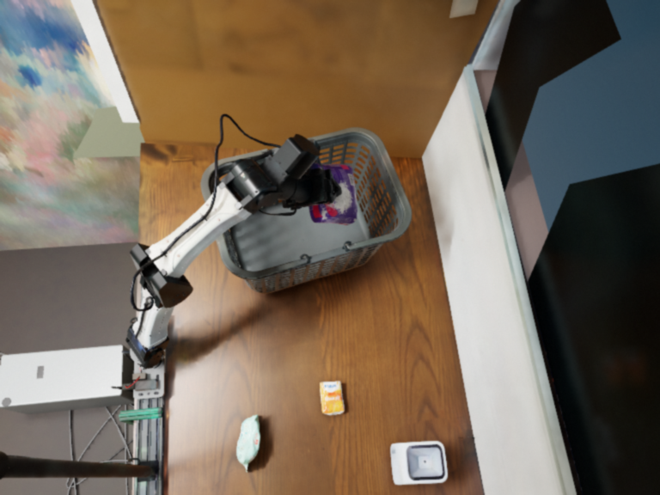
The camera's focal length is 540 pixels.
Prompt: What depth does the camera see the white barcode scanner near <431, 454> at?
A. 0.59 m
B. 1.24 m
Response: B

Prompt: Which is farther from the spot the photo was taken from, point <468, 459> or point <403, 0>?
A. point <403, 0>
B. point <468, 459>
Response: B

Prompt: Could you estimate how far point <436, 429> is from the camera?
A. 1.31 m
B. 1.89 m
Response: A

Prompt: For this image, is the camera closer to point <110, 357> or not, when compared with point <164, 124>?
A. Yes
B. No
Response: B

Prompt: the grey plastic basket near <269, 262> further than 3 m from cam
A. No
B. Yes
Response: A

Prompt: What's the straight distance from the grey plastic basket near <269, 262> over to the white barcode scanner near <431, 454>?
A. 0.33 m
B. 0.18 m
C. 0.61 m
Response: C

Prompt: Looking at this photo, what's the depth of point <228, 362>?
A. 0.68 m
B. 1.33 m
C. 0.35 m
Response: B

